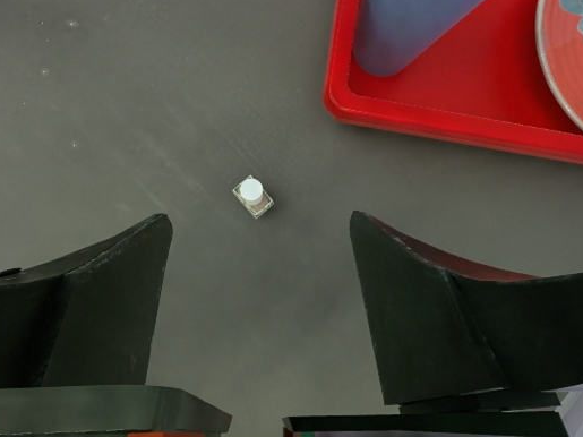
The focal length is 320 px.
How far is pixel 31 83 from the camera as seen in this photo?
0.26 meters

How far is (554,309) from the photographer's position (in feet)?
0.17

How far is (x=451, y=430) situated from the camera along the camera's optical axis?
6.9 cm

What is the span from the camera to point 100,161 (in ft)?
0.87

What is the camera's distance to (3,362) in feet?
0.18

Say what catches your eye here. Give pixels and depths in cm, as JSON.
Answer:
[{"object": "white nail polish cap", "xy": [247, 190], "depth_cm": 20.8}]

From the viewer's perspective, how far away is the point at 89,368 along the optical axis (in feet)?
0.26

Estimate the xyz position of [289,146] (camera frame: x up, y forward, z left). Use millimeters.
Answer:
(64, 280, 3)

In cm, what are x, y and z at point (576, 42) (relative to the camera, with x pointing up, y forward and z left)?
(15.3, 28.6, -24.7)

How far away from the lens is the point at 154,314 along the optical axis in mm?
126

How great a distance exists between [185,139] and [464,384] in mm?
262

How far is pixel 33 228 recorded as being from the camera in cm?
25.6

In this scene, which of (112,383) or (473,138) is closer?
(112,383)

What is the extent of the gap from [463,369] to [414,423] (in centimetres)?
1.6

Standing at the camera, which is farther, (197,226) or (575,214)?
(575,214)

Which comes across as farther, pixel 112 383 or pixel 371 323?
pixel 371 323

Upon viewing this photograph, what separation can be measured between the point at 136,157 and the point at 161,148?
23 millimetres

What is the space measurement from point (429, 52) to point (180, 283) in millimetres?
302
